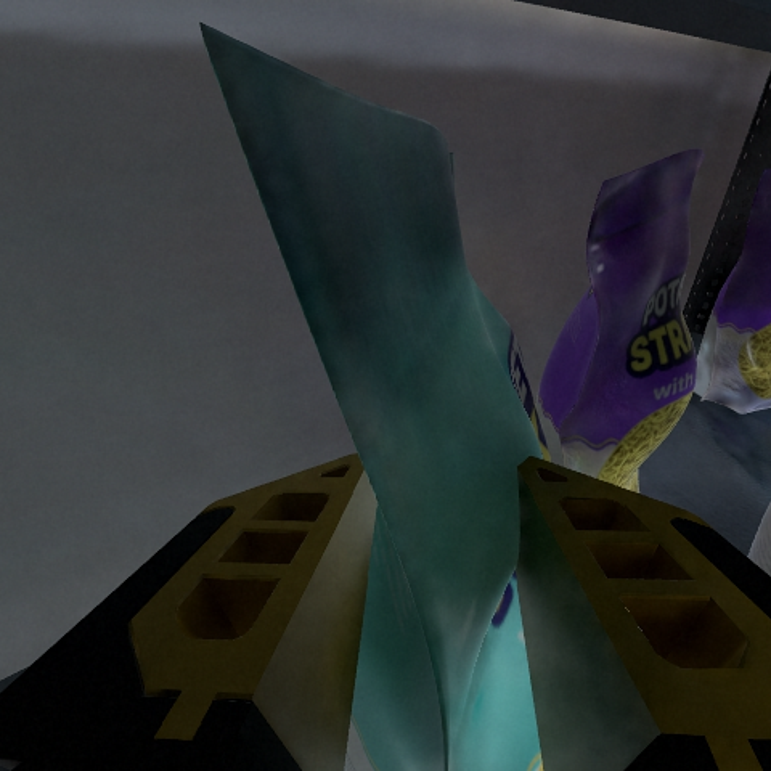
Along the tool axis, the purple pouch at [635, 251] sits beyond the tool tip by 13.3 centimetres.
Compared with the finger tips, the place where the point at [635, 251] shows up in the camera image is higher.
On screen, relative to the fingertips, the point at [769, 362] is higher.
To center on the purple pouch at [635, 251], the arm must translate right.
